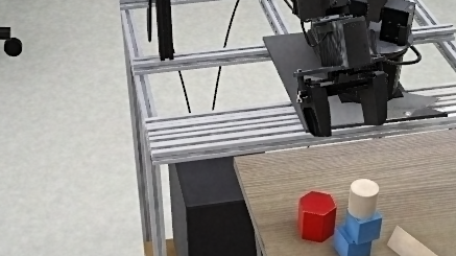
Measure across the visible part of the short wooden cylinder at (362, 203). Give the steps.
Physical size ~ 4.2 cm
Endpoints: (361, 219), (365, 178)
Size in the image = sqrt((365 - 361)**2 + (219 - 178)**2) = 41 px
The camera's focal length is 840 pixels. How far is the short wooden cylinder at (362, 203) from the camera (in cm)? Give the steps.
Depth = focal length * physical size / size in the image = 840 * 4.2 / 41 = 86.0 cm
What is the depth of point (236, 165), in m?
1.029
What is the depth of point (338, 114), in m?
1.106
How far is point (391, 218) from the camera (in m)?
0.949
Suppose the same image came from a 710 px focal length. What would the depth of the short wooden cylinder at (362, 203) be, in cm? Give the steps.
Depth = focal length * physical size / size in the image = 710 * 4.2 / 41 = 72.7 cm
